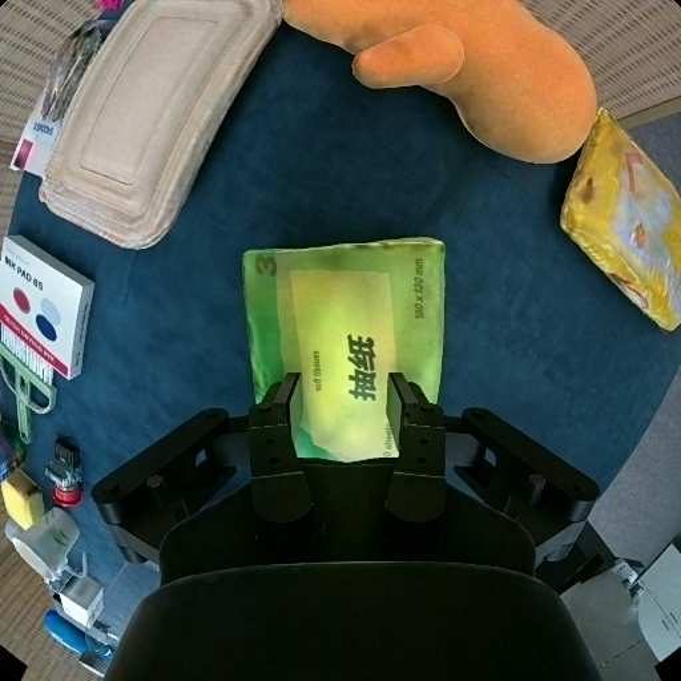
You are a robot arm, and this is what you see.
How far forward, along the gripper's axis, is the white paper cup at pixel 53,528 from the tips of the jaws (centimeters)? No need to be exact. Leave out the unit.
4
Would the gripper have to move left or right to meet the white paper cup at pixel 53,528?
left
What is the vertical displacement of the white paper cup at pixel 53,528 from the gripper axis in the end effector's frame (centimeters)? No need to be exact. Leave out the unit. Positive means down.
23
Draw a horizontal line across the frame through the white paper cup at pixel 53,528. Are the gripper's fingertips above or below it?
above
